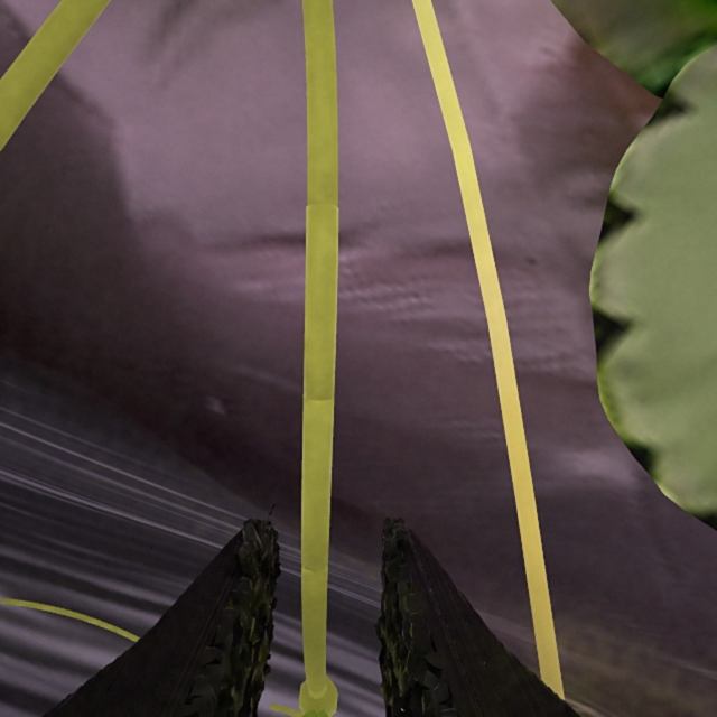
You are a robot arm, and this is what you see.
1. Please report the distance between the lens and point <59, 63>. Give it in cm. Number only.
6.9
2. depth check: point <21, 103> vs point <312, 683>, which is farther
point <312, 683>
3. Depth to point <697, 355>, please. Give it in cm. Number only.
5.5
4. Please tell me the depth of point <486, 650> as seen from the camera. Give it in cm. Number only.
6.0
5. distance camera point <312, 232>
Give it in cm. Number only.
6.6
